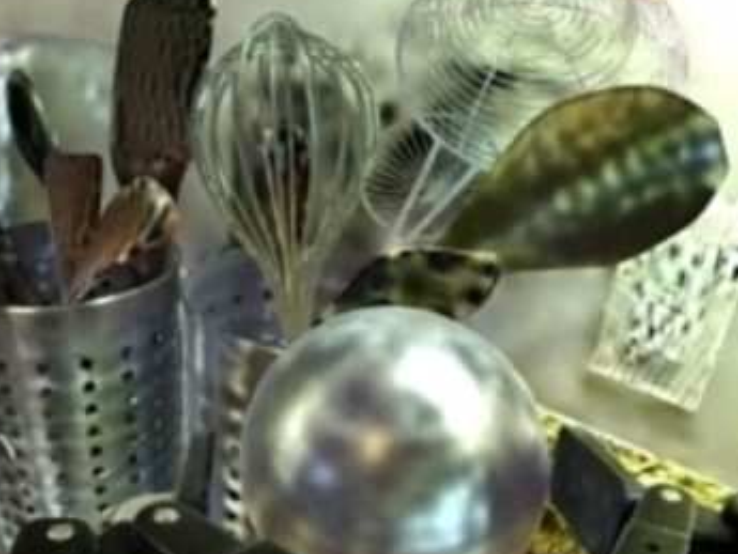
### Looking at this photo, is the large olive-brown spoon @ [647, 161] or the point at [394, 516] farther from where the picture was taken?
The large olive-brown spoon @ [647, 161].

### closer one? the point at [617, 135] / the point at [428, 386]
The point at [428, 386].

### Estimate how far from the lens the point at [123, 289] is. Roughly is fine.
Around 14 in.

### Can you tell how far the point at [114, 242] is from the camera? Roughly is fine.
Around 8 in.

